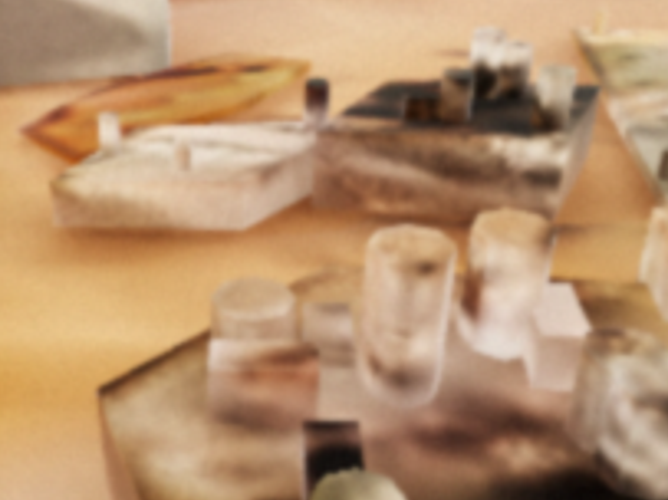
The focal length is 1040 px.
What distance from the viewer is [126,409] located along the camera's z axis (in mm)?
115

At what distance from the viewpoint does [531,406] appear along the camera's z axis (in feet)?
0.409

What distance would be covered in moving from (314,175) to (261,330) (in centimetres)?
8.9

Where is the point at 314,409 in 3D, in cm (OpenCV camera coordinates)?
(-0.2, 1.8, 11.5)

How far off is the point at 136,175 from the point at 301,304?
0.074 m

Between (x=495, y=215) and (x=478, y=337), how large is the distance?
15mm

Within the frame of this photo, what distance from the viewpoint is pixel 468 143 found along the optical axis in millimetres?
203

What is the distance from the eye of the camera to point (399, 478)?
0.112m

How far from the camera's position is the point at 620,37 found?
0.299 metres

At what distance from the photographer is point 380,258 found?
114 millimetres

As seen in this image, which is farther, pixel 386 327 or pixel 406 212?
pixel 406 212

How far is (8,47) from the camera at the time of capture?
260 mm

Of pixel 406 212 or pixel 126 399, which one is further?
pixel 406 212

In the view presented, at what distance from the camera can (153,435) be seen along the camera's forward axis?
0.112 meters

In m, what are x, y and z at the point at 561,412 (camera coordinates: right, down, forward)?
(0.026, 0.019, 0.124)

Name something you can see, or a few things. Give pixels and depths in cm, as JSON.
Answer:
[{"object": "dark electronic component", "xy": [534, 136], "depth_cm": 20.3}, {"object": "pale grey block", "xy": [51, 21], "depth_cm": 26.3}]

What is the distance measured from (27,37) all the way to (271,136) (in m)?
0.086
